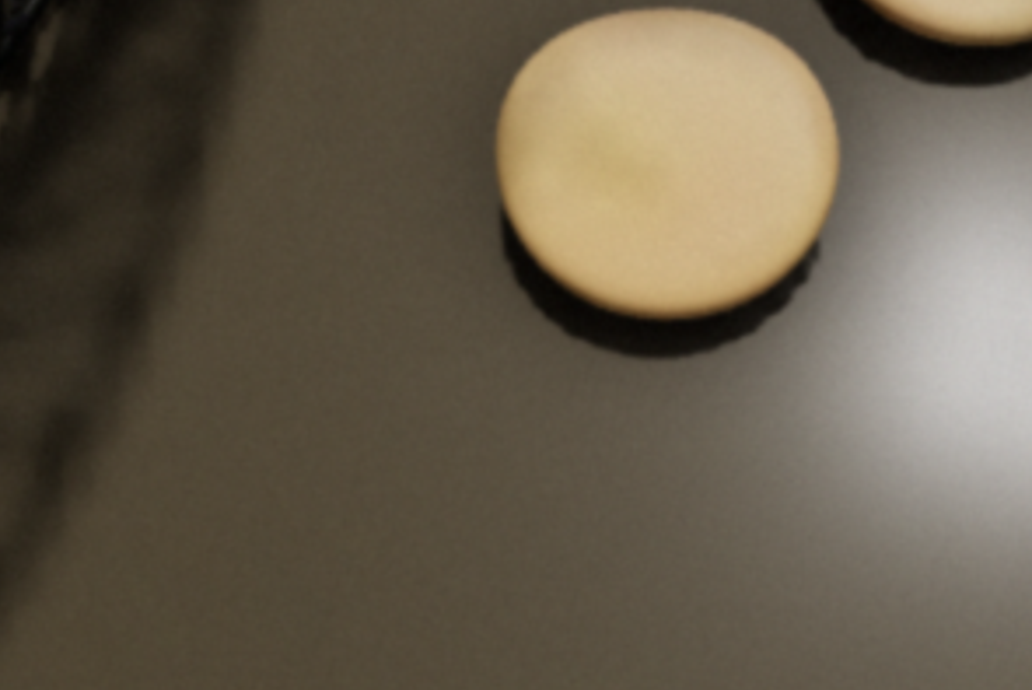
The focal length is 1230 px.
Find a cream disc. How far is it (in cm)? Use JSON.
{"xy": [666, 215], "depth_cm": 8.0}
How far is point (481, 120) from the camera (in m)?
0.093
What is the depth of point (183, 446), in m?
0.094
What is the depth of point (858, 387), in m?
0.081
